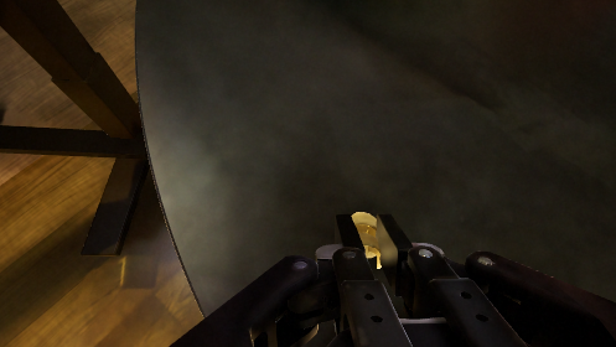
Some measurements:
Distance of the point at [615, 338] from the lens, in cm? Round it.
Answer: about 8cm
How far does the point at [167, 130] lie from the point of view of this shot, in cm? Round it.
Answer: about 22cm
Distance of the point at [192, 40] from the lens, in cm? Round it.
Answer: about 25cm
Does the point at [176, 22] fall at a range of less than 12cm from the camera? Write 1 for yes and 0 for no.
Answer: 0
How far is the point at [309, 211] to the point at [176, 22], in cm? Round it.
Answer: about 17cm
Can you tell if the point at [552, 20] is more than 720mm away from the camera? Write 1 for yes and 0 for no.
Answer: 0
